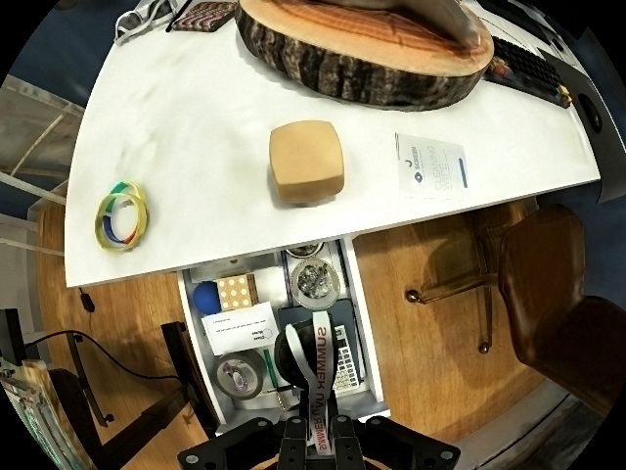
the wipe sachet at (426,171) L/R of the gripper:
right
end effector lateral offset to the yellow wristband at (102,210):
22.9cm to the left
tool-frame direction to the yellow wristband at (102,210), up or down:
up
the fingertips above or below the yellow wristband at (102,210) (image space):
below
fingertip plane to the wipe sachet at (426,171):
2.9cm
